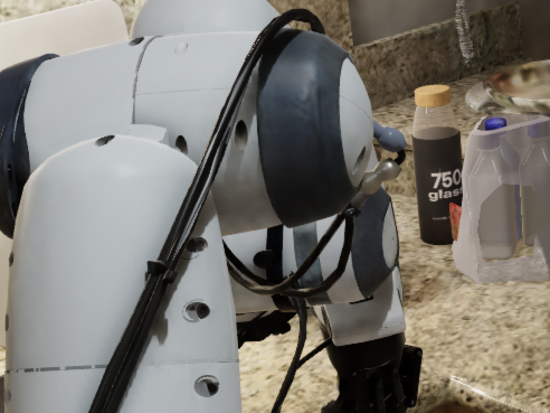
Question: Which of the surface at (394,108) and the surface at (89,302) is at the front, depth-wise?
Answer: surface at (89,302)

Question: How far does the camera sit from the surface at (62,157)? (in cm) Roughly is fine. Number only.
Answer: 60

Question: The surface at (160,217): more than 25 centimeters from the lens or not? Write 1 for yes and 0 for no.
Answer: 1

